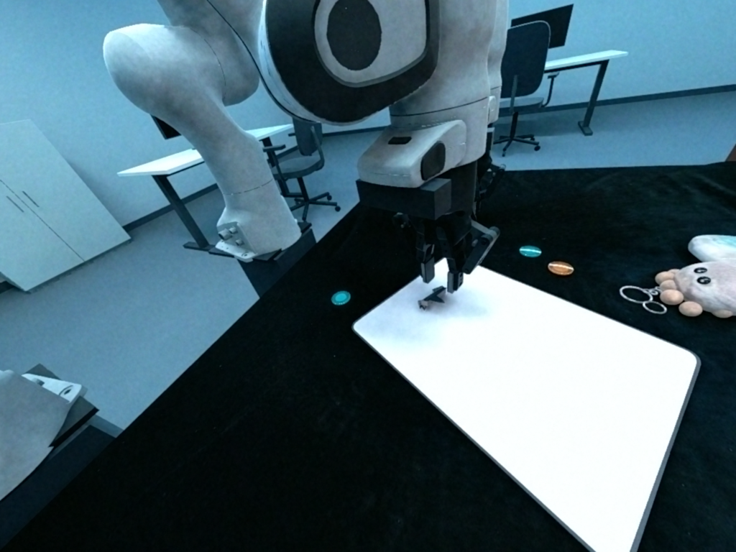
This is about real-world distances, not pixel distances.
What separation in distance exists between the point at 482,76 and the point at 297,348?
356 mm

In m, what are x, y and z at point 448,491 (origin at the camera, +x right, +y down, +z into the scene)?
(0.067, 0.179, 0.214)

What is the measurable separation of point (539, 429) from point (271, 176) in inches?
23.38

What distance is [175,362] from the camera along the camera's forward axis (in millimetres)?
1364

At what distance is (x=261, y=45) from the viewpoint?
18.7cm

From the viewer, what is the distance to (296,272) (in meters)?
0.511

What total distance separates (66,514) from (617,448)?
50.8cm

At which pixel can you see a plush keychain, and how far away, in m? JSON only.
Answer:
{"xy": [720, 297], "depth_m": 0.281}

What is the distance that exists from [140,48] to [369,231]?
1.435 feet

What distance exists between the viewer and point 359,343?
34.8 centimetres

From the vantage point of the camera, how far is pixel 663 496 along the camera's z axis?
0.629ft

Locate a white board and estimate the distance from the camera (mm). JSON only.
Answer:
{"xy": [474, 351], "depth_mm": 307}

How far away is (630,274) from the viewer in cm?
36.1

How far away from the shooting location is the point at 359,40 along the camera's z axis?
15.0 centimetres

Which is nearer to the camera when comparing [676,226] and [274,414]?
[274,414]

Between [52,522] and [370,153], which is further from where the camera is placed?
[52,522]

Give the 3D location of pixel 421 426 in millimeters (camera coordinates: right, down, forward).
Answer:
(53, 150, 256)

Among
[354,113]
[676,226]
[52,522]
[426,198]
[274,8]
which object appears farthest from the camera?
[676,226]

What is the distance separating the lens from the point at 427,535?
0.197m
